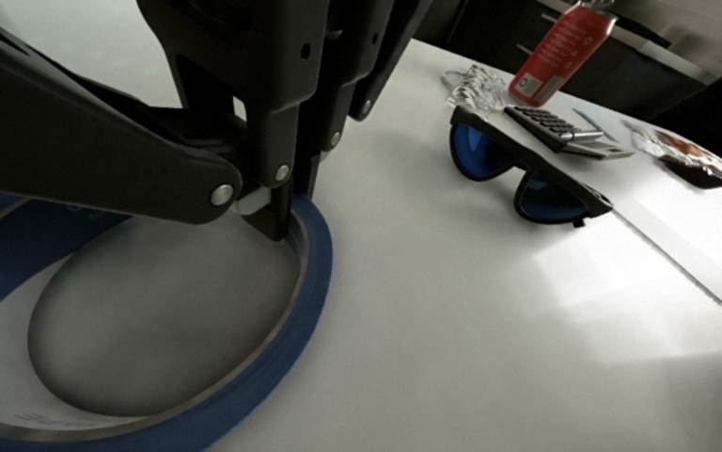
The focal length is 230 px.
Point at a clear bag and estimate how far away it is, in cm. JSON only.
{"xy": [476, 91], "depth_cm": 28.7}
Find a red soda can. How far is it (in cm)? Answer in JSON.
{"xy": [569, 30], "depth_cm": 29.9}
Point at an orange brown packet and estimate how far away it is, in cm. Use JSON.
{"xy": [702, 155], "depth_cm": 55.0}
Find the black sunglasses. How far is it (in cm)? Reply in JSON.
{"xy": [471, 157], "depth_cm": 18.2}
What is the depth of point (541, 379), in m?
0.106
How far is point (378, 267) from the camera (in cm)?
11.4
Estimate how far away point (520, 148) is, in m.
0.161
